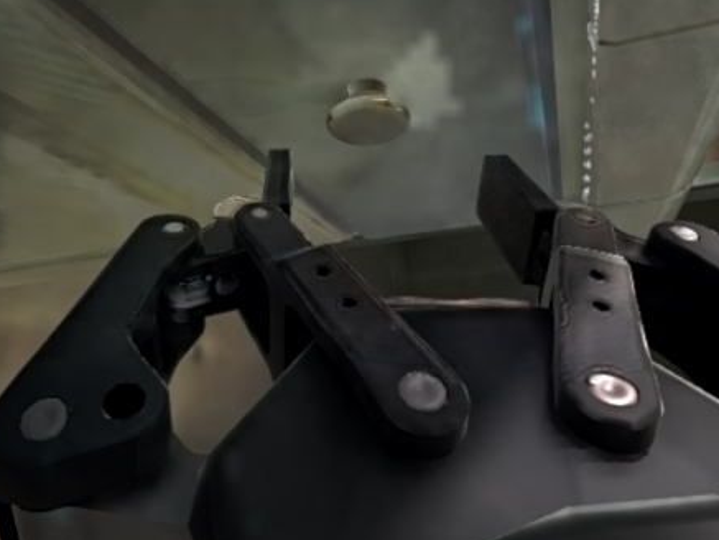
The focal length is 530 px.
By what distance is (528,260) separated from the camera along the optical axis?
14.3 centimetres

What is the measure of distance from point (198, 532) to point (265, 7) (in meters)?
0.136

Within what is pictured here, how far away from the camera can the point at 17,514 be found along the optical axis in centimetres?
7.5

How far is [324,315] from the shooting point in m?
0.087

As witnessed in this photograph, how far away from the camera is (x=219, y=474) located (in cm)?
7.3

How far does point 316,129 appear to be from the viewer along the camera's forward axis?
9.01 inches

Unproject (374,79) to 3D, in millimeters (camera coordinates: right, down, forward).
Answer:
(5, -77, 192)

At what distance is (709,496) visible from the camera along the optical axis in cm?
4.8

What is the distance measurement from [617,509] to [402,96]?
0.182 m

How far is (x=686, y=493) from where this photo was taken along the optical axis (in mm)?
78

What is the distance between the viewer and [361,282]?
3.71 inches

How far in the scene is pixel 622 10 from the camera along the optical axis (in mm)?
142

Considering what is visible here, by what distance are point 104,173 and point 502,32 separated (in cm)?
21.2

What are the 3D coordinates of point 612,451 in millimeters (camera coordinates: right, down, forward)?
(30, 19, 80)

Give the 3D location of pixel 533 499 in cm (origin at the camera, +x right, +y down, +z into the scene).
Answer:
(1.9, 2.3, 7.5)
